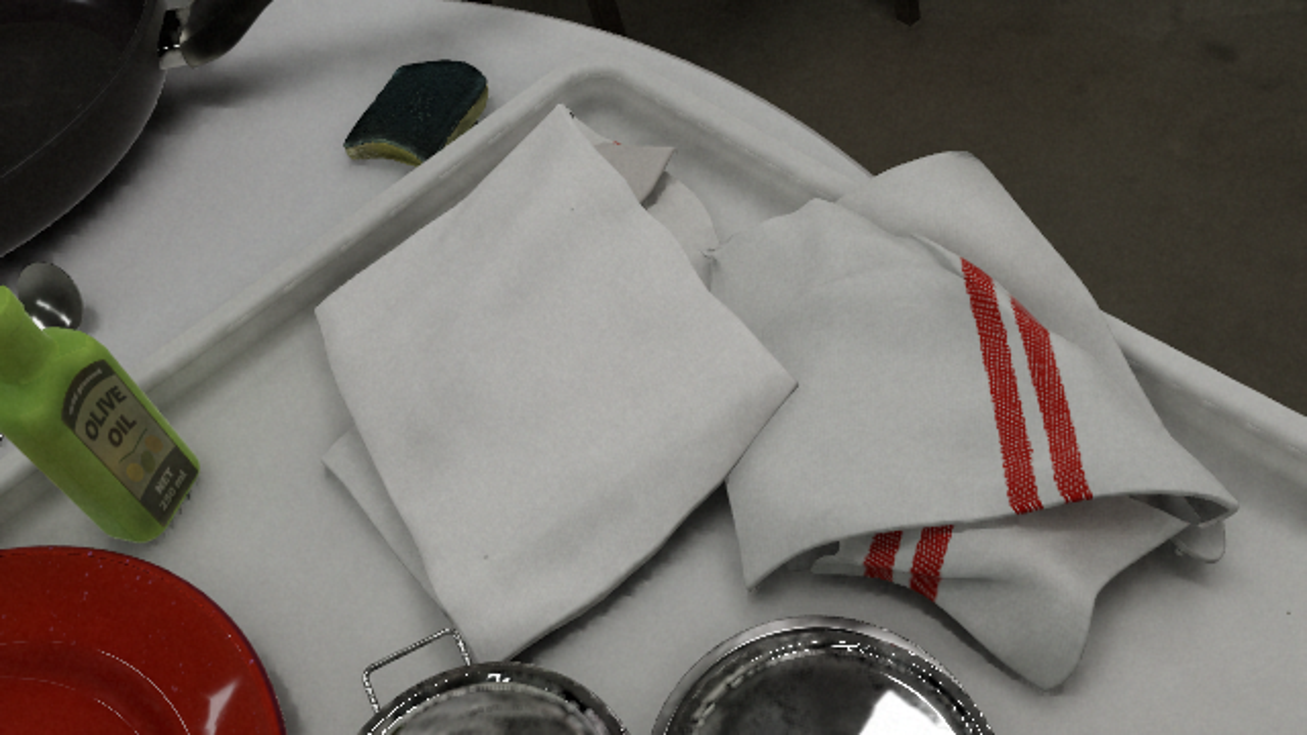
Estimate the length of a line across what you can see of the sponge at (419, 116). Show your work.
Real span ~ 6.5 cm
Endpoints: (387, 159), (462, 61)
Span in the image = sqrt((462 - 387)**2 + (159 - 61)**2) = 123 px
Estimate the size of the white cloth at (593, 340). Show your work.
Real span ~ 18.5 cm
Endpoints: (373, 524), (718, 237)
Span in the image = sqrt((718 - 373)**2 + (524 - 237)**2) = 449 px
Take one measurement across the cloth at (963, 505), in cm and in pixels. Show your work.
Real span ~ 19.8 cm
Endpoints: (763, 222), (1077, 667)
Span in the image = sqrt((1077 - 763)**2 + (667 - 222)**2) = 545 px
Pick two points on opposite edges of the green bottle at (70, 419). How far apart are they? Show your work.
Real span ~ 4.4 cm
Endpoints: (31, 461), (122, 367)
Span in the image = sqrt((122 - 31)**2 + (461 - 367)**2) = 131 px
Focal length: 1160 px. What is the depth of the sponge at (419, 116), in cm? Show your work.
Distance = focal length * real span / span in the image = 1160 * 6.5 / 123 = 61.3 cm
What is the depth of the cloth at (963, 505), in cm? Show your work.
Distance = focal length * real span / span in the image = 1160 * 19.8 / 545 = 42.1 cm
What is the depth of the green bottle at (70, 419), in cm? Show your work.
Distance = focal length * real span / span in the image = 1160 * 4.4 / 131 = 39.0 cm
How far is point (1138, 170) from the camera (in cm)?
149.6
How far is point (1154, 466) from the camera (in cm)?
34.4
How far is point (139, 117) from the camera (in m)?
0.596
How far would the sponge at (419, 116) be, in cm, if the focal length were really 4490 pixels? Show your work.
Distance = focal length * real span / span in the image = 4490 * 6.5 / 123 = 237.3 cm
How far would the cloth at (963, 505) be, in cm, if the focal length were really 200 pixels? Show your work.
Distance = focal length * real span / span in the image = 200 * 19.8 / 545 = 7.3 cm
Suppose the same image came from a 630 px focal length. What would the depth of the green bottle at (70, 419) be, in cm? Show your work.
Distance = focal length * real span / span in the image = 630 * 4.4 / 131 = 21.2 cm
